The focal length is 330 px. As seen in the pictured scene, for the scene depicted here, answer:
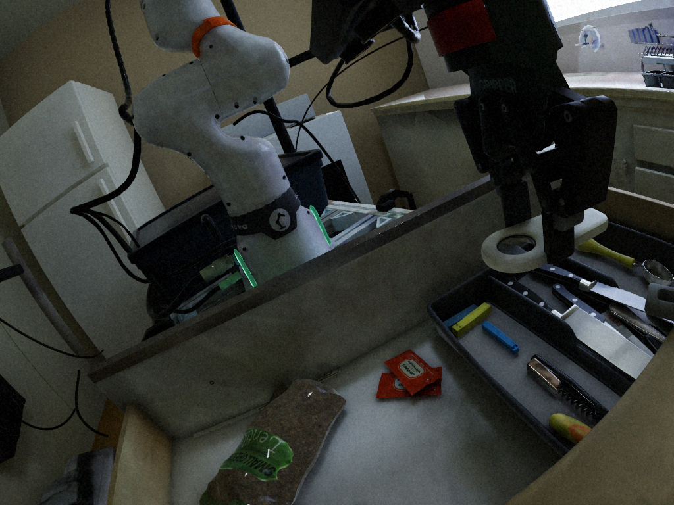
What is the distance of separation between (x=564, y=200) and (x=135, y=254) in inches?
26.78

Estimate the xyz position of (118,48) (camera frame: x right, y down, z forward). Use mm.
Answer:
(-429, -401, 457)

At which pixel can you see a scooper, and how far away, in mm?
[651,272], 308 mm

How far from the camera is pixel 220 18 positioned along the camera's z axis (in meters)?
0.38

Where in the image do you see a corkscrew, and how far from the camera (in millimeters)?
[557, 379], 268 millimeters

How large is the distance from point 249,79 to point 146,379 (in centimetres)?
42.7

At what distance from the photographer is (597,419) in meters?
0.21

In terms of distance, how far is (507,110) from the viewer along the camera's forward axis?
149mm

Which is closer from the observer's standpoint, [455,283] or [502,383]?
[502,383]

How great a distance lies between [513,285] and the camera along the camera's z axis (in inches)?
16.14

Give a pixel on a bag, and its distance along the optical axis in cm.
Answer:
(303, 431), 31.2 cm

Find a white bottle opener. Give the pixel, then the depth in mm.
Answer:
[493,246], 208 mm

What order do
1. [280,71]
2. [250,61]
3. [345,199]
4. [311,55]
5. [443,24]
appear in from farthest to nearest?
[345,199]
[311,55]
[280,71]
[250,61]
[443,24]

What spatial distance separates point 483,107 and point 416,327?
1.118 feet

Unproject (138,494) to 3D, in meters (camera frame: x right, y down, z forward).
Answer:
(-0.226, 0.275, 0.254)

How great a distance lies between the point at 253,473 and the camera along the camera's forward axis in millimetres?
263

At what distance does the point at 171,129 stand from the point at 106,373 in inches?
13.30

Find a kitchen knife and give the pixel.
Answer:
(567,301)

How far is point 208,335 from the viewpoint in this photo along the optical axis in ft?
1.18

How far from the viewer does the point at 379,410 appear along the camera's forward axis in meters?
0.35

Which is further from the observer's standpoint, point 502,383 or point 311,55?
point 311,55

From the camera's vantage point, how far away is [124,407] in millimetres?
353

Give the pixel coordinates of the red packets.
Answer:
[405,361]
